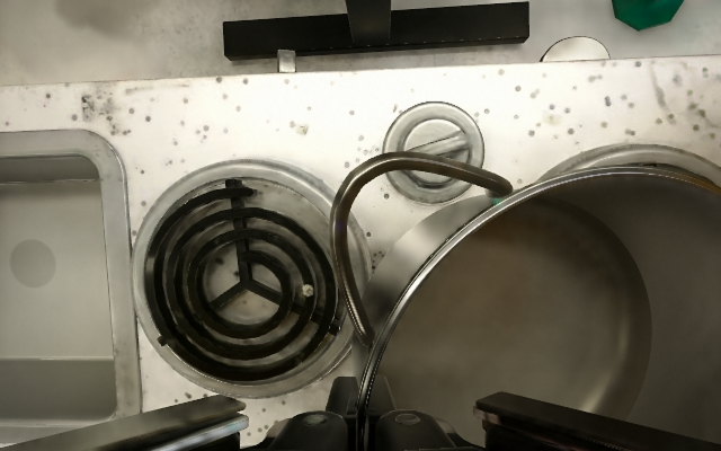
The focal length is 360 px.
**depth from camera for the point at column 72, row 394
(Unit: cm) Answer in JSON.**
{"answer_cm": 24.7}

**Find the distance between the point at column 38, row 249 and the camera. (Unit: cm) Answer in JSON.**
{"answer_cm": 28.4}

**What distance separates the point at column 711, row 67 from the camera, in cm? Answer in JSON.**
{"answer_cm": 18.5}

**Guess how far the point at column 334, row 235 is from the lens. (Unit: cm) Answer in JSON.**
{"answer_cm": 8.4}

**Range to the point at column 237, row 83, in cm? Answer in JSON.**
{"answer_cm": 20.0}

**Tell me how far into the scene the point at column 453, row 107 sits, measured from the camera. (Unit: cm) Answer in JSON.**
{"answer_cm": 18.8}

